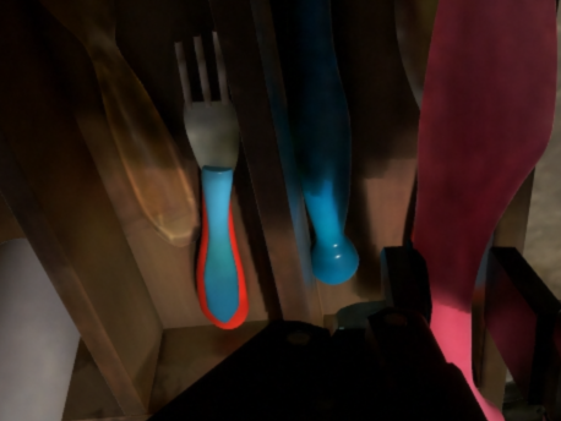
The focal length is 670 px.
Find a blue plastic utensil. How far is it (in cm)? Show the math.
Position in the image: (325, 185)
Opposite edges: (286, 106), (346, 101)
Size in the image = sqrt((346 - 286)^2 + (106 - 101)^2) = 60 px
Real size: about 1.9 cm
Distance from the camera = focal length * real size / size in the image = 670 * 1.9 / 60 = 21.2 cm
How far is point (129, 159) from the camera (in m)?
0.225
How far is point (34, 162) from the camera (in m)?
0.188
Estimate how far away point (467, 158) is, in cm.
13.9
